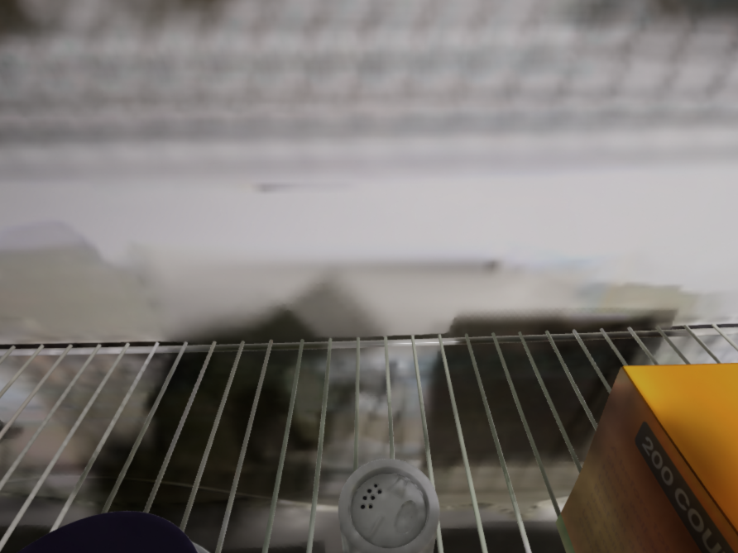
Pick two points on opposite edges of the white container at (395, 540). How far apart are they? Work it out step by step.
Actual span ≈ 3.7 cm
Edge pixels: (341, 537), (435, 537)
Span in the image = 435 − 341 = 94 px
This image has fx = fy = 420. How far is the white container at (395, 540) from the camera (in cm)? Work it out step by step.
Distance from the camera = focal length × actual span ÷ span in the image = 420 × 3.7 ÷ 94 = 16.5 cm
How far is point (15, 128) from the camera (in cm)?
28.3
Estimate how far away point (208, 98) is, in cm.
27.5
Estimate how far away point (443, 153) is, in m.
0.301
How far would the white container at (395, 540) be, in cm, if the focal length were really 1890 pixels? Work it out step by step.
Distance from the camera = focal length × actual span ÷ span in the image = 1890 × 3.7 ÷ 94 = 74.4 cm
